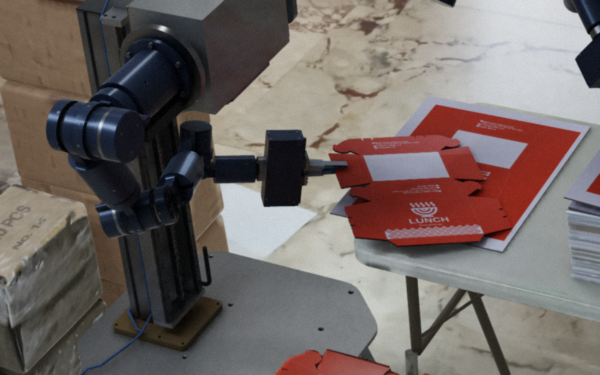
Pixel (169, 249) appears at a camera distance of 13 ft.
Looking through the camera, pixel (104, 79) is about 12 ft away.
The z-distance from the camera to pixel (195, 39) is 11 ft.
